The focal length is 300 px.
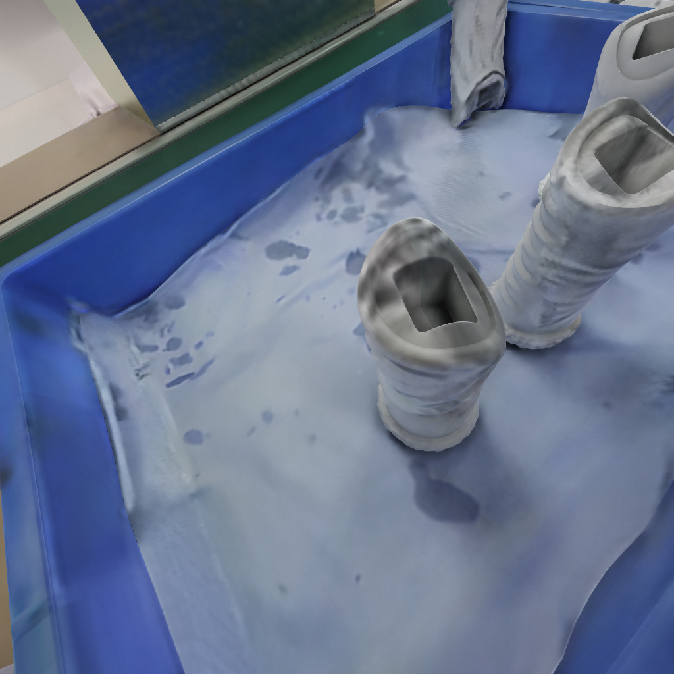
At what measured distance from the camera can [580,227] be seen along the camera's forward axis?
0.445 ft

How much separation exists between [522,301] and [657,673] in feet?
0.535

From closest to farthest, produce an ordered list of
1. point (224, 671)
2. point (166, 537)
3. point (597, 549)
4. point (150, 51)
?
point (597, 549) → point (224, 671) → point (166, 537) → point (150, 51)

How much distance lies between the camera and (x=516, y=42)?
33.5 centimetres

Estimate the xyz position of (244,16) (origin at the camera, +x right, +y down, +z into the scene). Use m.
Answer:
(-0.176, -0.611, 0.565)

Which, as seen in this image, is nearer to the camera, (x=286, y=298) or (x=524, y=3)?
(x=286, y=298)

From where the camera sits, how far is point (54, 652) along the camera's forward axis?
0.110 metres

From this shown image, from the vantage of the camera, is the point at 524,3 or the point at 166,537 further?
the point at 524,3

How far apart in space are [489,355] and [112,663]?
192mm

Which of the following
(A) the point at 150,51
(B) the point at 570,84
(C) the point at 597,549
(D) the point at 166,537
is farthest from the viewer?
(A) the point at 150,51

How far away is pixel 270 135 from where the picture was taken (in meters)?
0.298

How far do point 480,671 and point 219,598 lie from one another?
0.450ft

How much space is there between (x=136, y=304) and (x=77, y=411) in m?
0.139

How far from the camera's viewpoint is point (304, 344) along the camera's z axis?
0.261m

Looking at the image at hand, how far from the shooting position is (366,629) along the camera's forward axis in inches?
6.28

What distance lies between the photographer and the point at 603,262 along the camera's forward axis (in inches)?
5.74

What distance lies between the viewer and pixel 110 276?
0.283 metres

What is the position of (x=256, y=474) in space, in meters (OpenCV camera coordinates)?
(-0.058, 0.098, 0.212)

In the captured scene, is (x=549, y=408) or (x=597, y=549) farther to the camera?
(x=549, y=408)

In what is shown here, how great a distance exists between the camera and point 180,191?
0.278 m

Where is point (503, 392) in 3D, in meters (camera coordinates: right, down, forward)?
(0.118, 0.039, 0.210)

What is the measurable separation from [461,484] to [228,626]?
155mm

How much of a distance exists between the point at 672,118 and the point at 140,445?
44.3cm
